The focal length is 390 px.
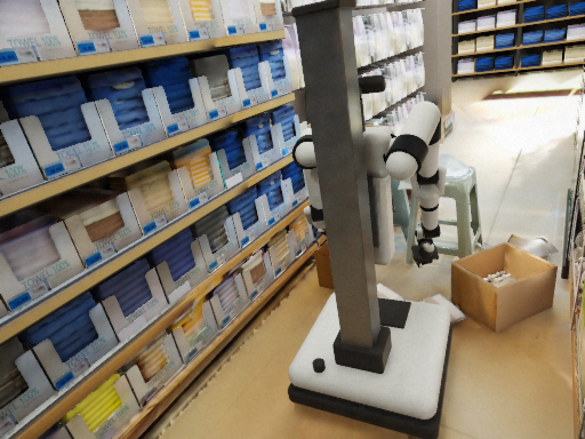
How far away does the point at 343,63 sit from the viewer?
854 mm

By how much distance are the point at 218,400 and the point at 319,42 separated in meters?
1.277

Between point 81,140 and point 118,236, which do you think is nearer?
point 81,140

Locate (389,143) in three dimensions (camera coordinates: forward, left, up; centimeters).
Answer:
(105.4, -26.1, 20.5)

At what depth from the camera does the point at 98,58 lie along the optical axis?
3.431ft

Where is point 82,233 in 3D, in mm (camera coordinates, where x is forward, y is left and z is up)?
(1099, 590, -40)

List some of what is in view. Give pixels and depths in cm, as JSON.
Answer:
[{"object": "light green plastic stool", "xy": [450, 188], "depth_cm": 181.1}]

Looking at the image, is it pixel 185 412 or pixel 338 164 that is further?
pixel 185 412

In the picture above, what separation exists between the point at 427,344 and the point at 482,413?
0.269 metres

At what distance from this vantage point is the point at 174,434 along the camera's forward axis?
1.365 metres

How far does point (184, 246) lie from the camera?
1422 mm

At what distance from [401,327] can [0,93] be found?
4.451 feet

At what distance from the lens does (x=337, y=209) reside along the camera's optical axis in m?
1.023

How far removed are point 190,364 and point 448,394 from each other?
0.936m

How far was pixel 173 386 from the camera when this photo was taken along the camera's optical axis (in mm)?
1396

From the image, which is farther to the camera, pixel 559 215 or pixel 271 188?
pixel 559 215

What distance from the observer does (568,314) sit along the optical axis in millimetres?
1568

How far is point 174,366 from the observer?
1447 mm
